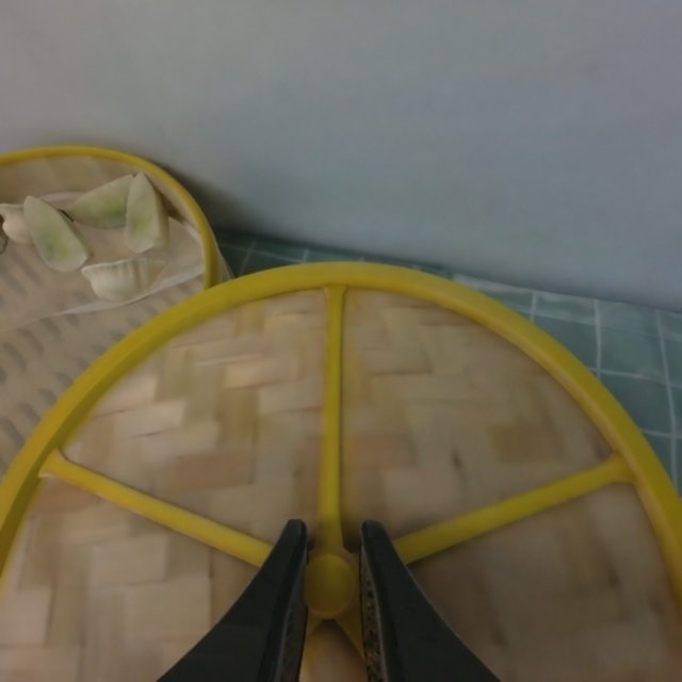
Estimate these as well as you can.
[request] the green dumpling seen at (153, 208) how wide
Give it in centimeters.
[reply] Roughly 3.0 cm.
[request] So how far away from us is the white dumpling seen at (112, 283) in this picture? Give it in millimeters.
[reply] Roughly 280 mm.
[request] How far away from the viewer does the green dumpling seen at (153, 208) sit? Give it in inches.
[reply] Roughly 12.0 in.
